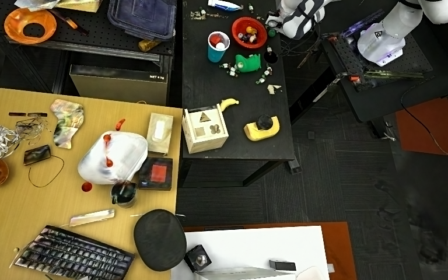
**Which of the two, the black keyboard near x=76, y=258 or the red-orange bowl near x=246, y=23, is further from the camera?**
The red-orange bowl.

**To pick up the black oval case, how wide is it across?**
165 millimeters.

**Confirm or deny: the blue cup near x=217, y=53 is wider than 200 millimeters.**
No.

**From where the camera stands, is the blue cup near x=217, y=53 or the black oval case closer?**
The black oval case.

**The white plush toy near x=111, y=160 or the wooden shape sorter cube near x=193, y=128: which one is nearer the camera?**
The white plush toy.

